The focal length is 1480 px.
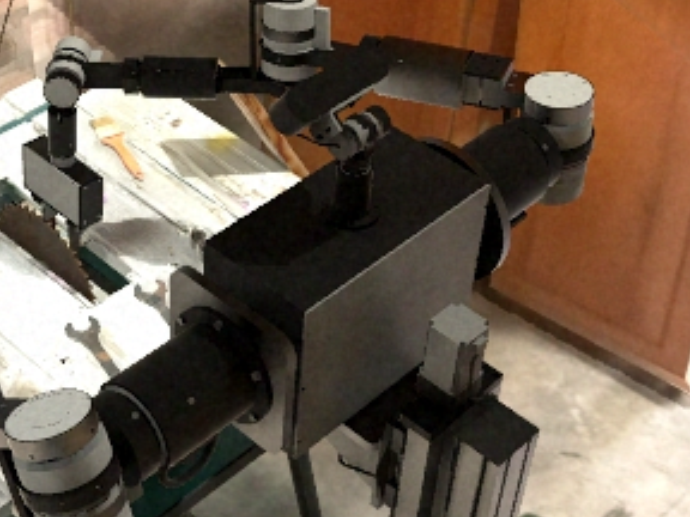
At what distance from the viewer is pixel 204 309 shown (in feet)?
5.51

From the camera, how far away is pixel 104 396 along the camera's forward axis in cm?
160.3

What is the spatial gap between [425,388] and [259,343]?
0.24m

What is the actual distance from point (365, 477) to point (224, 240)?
1.287 feet

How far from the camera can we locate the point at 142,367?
162.9 centimetres

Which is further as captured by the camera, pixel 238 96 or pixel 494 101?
pixel 238 96

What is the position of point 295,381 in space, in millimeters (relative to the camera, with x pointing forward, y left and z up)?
(1709, 57, -143)

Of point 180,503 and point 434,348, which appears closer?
point 434,348

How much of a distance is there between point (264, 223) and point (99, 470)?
36.1cm

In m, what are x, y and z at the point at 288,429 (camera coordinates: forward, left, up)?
(1.711, 0.065, -0.198)

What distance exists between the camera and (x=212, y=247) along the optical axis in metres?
1.70

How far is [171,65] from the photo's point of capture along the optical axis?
2161mm

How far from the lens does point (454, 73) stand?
2.05 meters

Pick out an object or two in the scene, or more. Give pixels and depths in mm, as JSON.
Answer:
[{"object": "dark circular saw blade", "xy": [51, 247], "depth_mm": 2287}, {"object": "orange handled paint brush", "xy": [111, 137], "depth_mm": 2529}]

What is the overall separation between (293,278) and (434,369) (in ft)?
0.70

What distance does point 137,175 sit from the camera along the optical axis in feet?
8.07

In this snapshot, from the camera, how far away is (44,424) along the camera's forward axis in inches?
60.24

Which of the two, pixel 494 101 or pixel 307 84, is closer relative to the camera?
pixel 307 84
